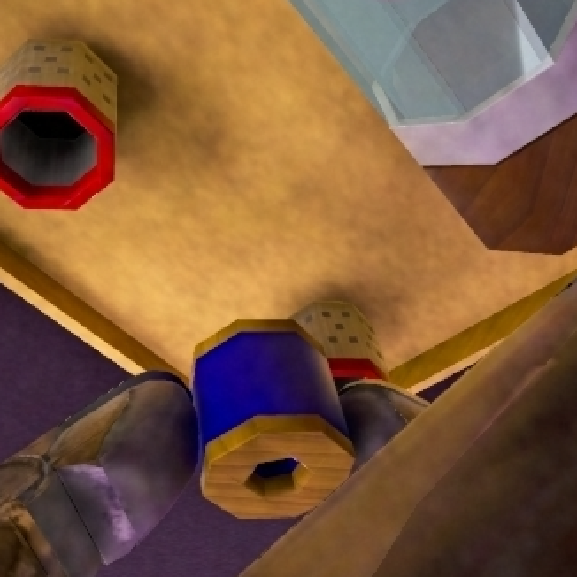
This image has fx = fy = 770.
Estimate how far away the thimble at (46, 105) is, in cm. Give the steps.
True span ≈ 2.5 cm
Edge pixels: (46, 39), (46, 208)
Span in pixels = 208 − 39 = 169 px
Distance = focal length × true span ÷ span in pixels = 770 × 2.5 ÷ 169 = 11.4 cm
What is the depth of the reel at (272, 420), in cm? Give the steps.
True span ≈ 3.0 cm
Edge pixels: (261, 318), (283, 516)
Span in pixels = √((283 − 261)² + (516 − 318)²) = 199 px
Distance = focal length × true span ÷ span in pixels = 770 × 3.0 ÷ 199 = 11.6 cm
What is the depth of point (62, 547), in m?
0.100
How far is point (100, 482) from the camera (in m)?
0.102
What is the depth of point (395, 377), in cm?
17.5
